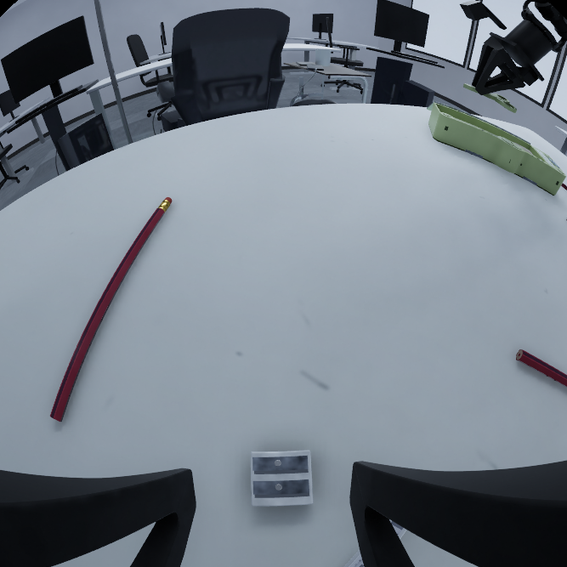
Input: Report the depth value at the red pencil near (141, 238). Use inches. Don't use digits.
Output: Seven inches.
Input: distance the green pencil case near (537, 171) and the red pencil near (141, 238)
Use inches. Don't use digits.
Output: Twenty-one inches.
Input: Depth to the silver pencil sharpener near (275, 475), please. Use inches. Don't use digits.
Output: Four inches.
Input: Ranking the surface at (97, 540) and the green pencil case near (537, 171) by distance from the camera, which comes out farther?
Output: The green pencil case near (537, 171).
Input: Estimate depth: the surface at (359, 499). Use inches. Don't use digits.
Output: Two inches.
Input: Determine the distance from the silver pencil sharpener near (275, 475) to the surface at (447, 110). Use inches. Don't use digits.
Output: Twenty-one inches.
